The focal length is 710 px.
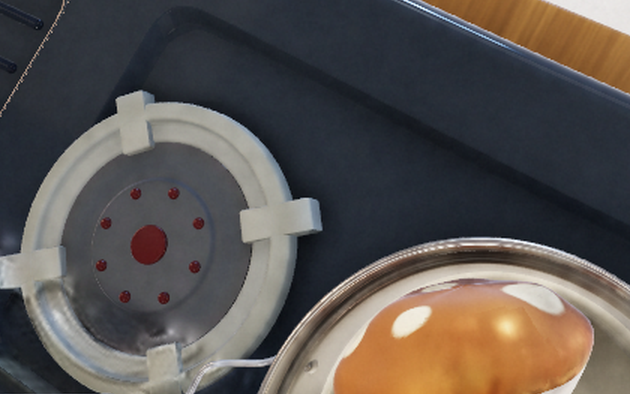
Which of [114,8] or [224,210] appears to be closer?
[224,210]

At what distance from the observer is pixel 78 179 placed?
21.7 cm

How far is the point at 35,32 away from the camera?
236 millimetres

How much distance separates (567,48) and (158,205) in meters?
0.14

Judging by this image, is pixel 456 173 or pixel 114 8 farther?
pixel 114 8

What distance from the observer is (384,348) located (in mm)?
132

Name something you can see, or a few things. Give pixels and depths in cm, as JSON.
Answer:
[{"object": "mushroom", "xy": [414, 390], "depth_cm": 12.1}]

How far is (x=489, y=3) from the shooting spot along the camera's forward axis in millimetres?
230

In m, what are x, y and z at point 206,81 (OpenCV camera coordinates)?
(-0.032, -0.034, 0.213)

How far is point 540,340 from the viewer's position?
0.401ft

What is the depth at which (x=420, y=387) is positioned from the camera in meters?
0.12

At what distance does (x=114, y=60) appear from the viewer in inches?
8.65

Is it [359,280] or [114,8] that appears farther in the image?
[114,8]

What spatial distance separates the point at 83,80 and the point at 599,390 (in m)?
0.17

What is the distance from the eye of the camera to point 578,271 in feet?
0.46

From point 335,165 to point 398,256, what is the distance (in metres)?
0.06

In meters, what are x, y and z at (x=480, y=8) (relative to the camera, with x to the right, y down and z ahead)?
(0.056, -0.064, 0.231)

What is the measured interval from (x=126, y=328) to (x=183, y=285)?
0.02 m
